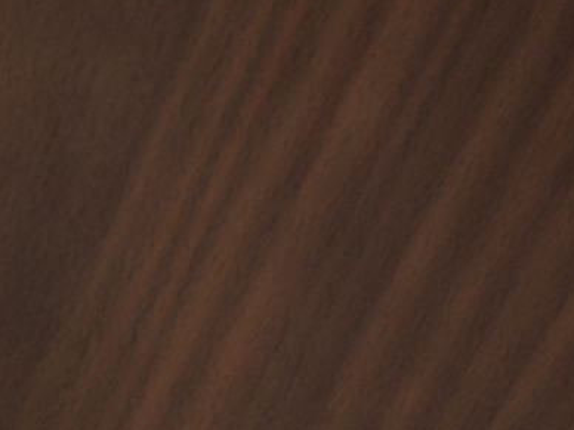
Based on this photo, what's the distance between the spot at (27,389) and the spot at (571,256) (inches)? No need to be exact. Leave out the unit.
Answer: 3
I want to know how far the spot at (395,163) is from the camera. Report lengths in inches. No need to be exact. Leave out the unit.
Answer: 8
Depth to the spot at (354,161), please. Report lengths in inches. No need to be exact. Leave out the unit.
Answer: 8
Given 5 inches, is the spot at (394,275) nearer the camera than that? Reply YES or NO.
Answer: NO.
How far back from the lens is the spot at (571,256) (inches)? No need to be exact. Leave out the unit.
Answer: 9
Need depth of the spot at (385,217) from the camera. Report lengths in inches. No need to be exact. Leave out the unit.
Answer: 9
For this image, determine the depth of the spot at (219,12). Report lengths in inches. No need to be exact. Leave out the unit.
Answer: 8
